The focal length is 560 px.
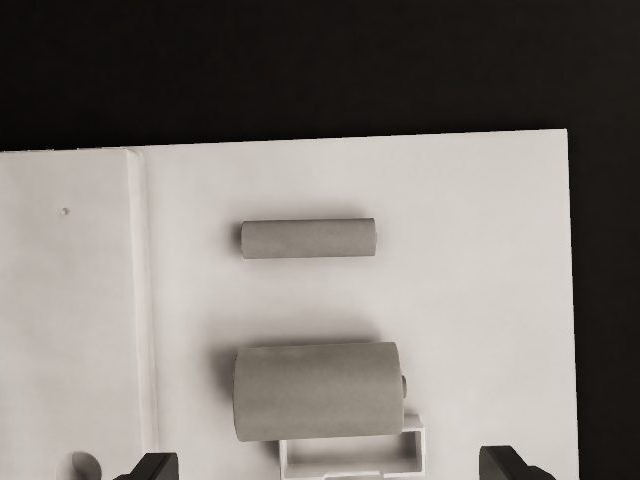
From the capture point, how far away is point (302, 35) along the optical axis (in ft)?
0.742

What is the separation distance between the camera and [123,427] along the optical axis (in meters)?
0.209

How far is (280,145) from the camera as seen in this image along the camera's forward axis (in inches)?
8.67

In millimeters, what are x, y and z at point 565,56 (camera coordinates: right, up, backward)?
(99, 74, -225)

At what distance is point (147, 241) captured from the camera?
0.727 feet

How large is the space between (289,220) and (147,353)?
0.075 m

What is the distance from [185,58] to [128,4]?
3.1cm

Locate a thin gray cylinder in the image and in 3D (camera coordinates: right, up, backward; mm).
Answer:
(287,238), at (-12, 1, -207)

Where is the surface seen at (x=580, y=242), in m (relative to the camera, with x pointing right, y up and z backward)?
(0.106, -0.001, -0.226)

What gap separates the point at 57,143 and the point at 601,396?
0.795 feet

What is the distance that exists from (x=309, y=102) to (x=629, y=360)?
0.167 metres

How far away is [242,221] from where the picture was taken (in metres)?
0.221

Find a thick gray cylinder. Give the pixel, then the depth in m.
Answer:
[376, 384], 0.190 m

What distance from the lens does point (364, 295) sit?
221 mm

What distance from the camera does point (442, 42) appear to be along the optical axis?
0.740 feet

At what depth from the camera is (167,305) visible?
22.2 cm
